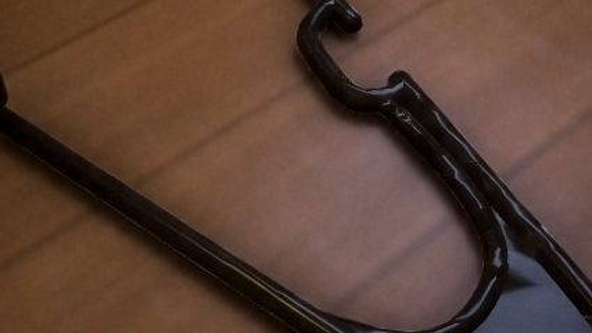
Where along the depth axis is point x=312, y=56, counting from the camera? Give it in mm. -> That's 233 millimetres.
What depth does the camera see point x=302, y=11 at? Give it in mm. -> It's 254 millimetres away.
Assess if point x=13, y=14 is at a larger distance from the camera than point x=68, y=332. -> Yes.
Can you tell how far point x=352, y=54 is from the camera? Give it in mm. -> Point x=352, y=54 sits about 242 millimetres away.
From the camera, how far is point x=21, y=118? Give it in mm. -> About 215 millimetres from the camera.
